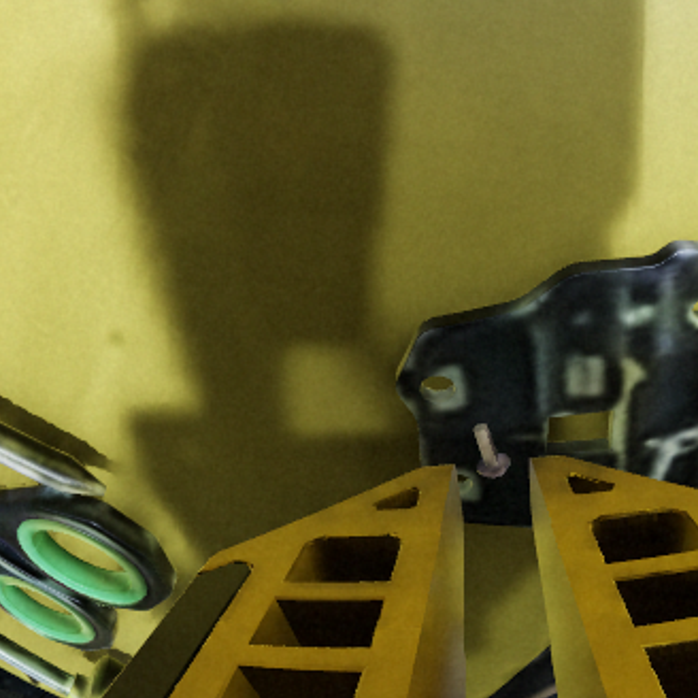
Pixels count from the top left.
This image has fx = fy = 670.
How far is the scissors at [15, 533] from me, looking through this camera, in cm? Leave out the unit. 13.3
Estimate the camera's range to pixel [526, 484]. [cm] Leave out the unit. 10.7
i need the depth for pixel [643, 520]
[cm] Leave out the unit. 6.8
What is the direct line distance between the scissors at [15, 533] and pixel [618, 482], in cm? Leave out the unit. 12.4
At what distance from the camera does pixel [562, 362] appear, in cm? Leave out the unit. 9.2
